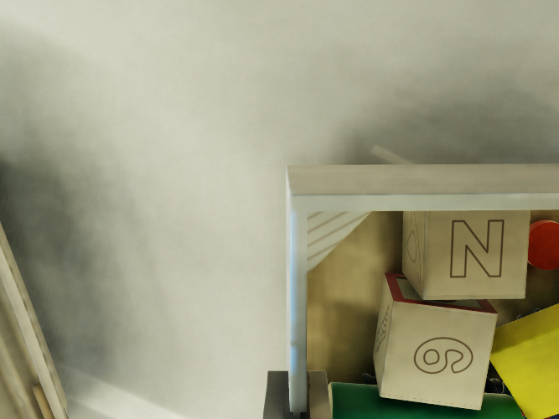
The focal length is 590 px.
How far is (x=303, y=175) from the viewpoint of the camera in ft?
0.544

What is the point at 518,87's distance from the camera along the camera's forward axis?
212 mm

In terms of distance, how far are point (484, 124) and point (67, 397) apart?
0.633 ft

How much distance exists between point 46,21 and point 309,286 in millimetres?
132

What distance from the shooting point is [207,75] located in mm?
215

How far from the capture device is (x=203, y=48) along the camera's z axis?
213mm

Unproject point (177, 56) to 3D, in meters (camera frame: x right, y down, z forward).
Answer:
(-0.037, -0.055, 0.214)

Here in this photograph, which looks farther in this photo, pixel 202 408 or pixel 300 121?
pixel 202 408

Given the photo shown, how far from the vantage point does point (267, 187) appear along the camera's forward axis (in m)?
0.221

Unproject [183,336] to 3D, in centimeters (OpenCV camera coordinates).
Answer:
(-3.8, 5.0, 23.3)

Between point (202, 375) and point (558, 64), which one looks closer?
point (558, 64)

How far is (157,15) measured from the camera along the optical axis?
212 mm

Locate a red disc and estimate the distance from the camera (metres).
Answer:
(555, 253), 0.191 metres

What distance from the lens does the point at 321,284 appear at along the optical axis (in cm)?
19.8

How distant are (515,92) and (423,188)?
9.6 cm

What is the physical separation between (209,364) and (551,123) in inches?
6.22

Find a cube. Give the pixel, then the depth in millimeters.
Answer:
(407, 356), 170 millimeters

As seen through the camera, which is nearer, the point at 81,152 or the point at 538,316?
the point at 538,316

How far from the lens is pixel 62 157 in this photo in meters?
0.222
